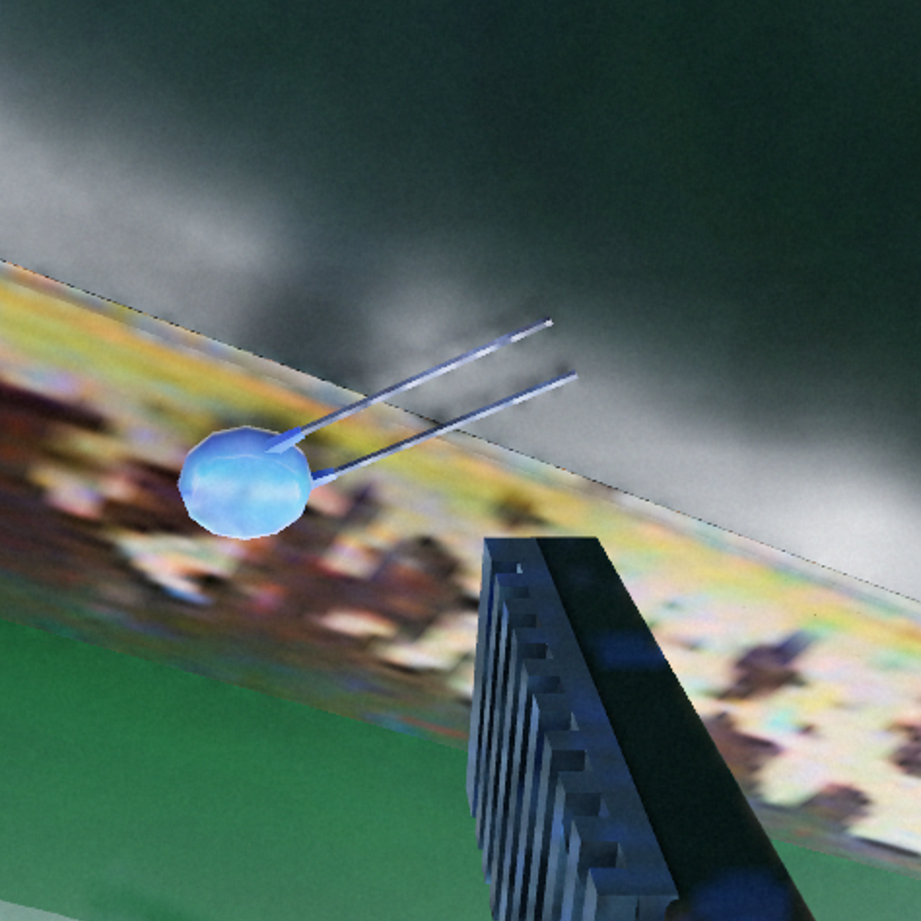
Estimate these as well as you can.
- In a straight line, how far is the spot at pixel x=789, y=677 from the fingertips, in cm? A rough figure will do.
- 8 cm
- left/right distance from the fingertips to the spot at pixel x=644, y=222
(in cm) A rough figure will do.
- right by 4 cm
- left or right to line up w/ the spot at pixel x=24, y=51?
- left
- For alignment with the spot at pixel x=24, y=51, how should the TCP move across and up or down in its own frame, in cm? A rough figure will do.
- left by 1 cm; up by 5 cm
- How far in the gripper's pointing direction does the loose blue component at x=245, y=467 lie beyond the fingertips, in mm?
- 20 mm
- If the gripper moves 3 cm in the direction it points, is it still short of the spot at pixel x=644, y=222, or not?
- nope
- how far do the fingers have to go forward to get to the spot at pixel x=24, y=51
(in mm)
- 12 mm
